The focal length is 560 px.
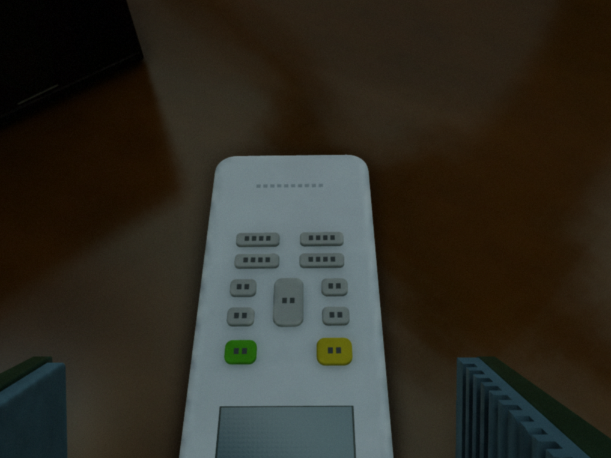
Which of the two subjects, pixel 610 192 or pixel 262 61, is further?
pixel 262 61

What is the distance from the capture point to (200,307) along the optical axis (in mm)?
166

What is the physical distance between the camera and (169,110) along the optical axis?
0.784 ft

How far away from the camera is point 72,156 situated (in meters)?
0.224

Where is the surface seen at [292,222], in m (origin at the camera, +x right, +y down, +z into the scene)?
(-0.004, -0.002, 0.184)

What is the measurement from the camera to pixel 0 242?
20.0 centimetres

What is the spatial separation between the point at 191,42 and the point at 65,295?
5.49 inches

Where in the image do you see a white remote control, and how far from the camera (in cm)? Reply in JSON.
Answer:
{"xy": [294, 281], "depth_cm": 16.9}

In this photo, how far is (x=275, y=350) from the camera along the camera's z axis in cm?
15.8

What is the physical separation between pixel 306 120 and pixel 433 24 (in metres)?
0.090

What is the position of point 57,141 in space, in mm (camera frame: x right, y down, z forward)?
(-102, -36, 229)

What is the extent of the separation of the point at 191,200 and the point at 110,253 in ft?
0.114

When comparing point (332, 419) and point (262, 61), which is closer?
point (332, 419)

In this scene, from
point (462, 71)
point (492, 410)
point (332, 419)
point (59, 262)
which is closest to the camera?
point (492, 410)

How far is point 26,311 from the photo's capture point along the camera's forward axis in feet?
0.603

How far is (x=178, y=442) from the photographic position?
6.25 inches

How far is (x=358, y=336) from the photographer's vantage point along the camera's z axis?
0.160m

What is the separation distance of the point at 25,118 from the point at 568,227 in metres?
0.222
